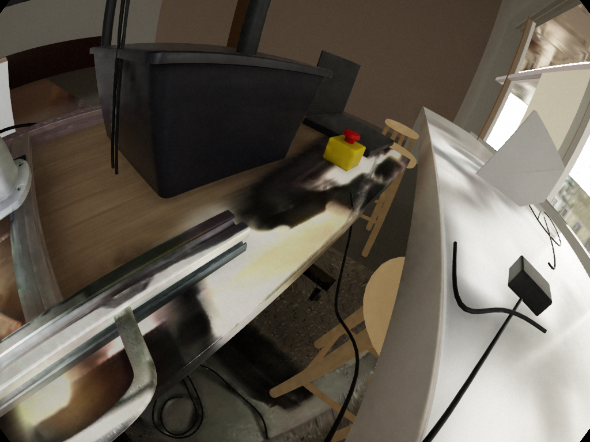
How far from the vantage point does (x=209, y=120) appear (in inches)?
10.57

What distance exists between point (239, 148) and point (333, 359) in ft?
1.50

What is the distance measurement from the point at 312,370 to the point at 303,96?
0.60 m

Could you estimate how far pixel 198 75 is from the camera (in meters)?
0.21

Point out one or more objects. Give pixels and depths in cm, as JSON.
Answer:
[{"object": "stop button", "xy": [345, 146], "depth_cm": 51.4}, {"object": "stool", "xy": [390, 195], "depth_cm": 121.7}, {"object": "charger", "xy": [518, 278], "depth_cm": 19.4}, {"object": "tub", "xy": [256, 114], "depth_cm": 32.6}, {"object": "cord", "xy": [489, 309], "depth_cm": 15.8}]

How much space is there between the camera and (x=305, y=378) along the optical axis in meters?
0.56

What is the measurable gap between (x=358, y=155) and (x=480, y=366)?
1.591 feet

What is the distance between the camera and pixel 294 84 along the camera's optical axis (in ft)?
1.11

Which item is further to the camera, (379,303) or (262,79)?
(379,303)

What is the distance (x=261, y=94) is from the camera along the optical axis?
304mm

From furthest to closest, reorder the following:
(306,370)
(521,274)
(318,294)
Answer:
(318,294) → (306,370) → (521,274)

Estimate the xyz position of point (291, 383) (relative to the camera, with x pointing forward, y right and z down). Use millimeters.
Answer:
(611, -9, 469)

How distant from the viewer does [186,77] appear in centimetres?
20.3

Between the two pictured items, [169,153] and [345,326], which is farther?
[345,326]

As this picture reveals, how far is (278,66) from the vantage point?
0.28 metres

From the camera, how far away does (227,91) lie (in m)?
0.26

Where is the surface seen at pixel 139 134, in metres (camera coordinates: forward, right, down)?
(0.256, -0.195, -0.108)

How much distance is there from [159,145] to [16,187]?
8.11 inches
